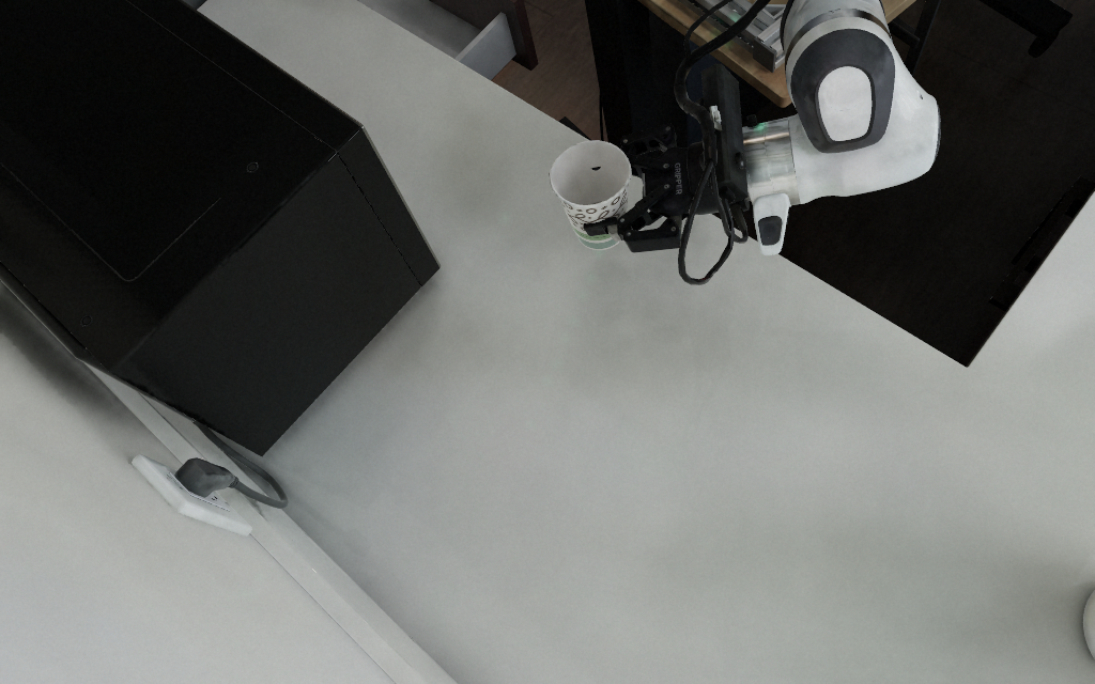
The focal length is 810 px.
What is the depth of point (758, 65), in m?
1.098
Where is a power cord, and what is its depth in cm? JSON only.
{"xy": [268, 500], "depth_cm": 82.7}
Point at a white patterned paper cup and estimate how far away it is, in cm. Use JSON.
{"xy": [592, 191], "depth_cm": 93.0}
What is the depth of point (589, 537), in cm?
86.4
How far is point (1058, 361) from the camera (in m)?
0.858
